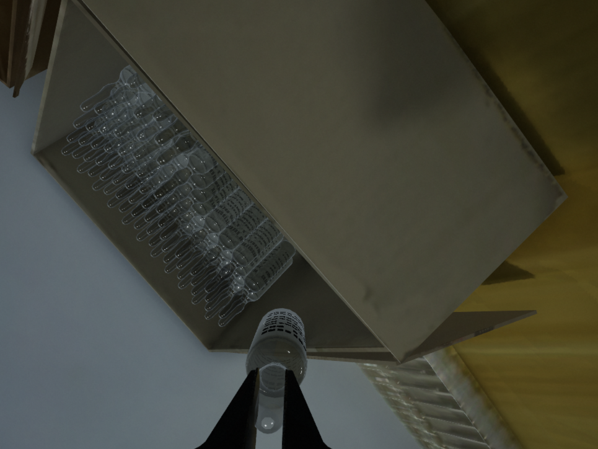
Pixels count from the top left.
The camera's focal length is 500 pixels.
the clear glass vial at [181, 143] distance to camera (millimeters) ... 314
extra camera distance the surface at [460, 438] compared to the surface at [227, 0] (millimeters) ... 248
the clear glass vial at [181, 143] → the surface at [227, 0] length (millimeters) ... 128
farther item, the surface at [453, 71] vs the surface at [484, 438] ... surface at [484, 438]
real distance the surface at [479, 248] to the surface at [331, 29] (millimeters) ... 116
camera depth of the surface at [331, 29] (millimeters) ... 209
